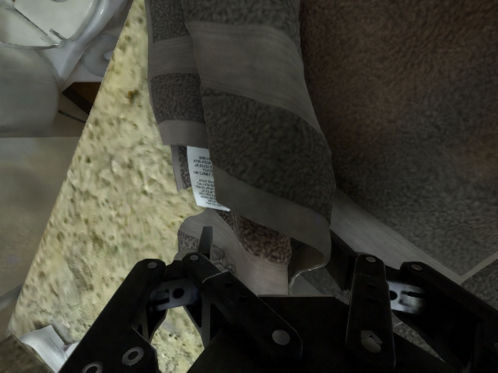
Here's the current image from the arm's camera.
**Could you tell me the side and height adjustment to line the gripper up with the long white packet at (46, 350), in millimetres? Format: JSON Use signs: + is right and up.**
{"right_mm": -278, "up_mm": -225}

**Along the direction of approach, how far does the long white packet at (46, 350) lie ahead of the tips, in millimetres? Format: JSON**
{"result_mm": 118}

